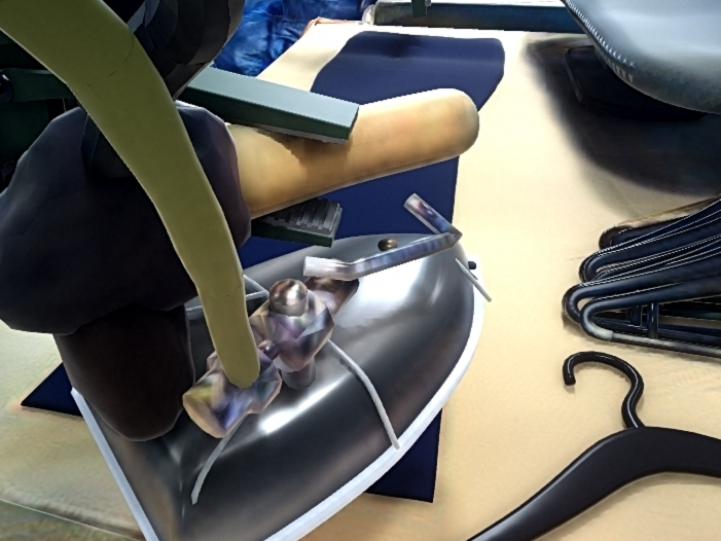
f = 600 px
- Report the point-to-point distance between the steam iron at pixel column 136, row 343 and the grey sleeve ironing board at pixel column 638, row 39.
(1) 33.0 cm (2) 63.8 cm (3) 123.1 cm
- (2)
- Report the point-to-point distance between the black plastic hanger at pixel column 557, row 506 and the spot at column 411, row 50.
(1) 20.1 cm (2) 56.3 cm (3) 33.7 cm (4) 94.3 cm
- (4)
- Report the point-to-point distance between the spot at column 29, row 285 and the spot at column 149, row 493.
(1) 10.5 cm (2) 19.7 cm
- (1)
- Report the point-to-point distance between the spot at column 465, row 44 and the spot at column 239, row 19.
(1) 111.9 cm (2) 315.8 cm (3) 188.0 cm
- (1)
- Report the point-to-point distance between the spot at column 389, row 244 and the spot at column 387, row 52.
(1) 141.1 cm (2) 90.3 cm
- (2)
